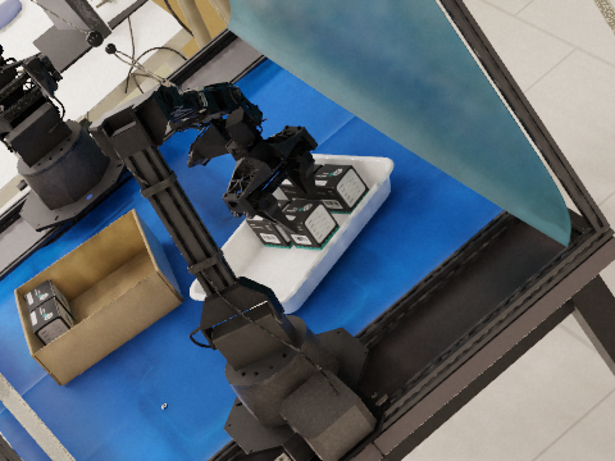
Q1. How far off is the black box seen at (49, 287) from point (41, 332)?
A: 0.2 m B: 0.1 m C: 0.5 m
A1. B

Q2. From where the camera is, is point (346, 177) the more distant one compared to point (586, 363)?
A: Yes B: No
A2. B

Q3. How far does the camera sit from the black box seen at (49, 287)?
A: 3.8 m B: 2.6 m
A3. A

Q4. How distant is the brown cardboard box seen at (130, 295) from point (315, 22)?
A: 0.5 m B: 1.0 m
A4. A

